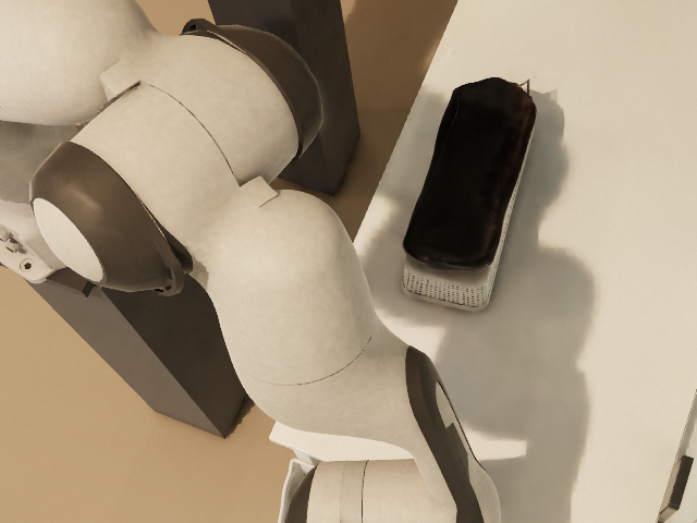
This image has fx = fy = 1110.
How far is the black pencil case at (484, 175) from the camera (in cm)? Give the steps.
Physical size: about 9.5 cm
Opposite edges: (432, 158), (515, 185)
Size in the image = sqrt((515 - 432)^2 + (185 - 158)^2) = 87 px
Depth = focal length * physical size / size in the image = 1110 * 9.5 / 87 = 121.2 cm
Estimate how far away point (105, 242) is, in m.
0.688
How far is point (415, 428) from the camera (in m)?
0.833
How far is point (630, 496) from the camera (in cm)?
111.5
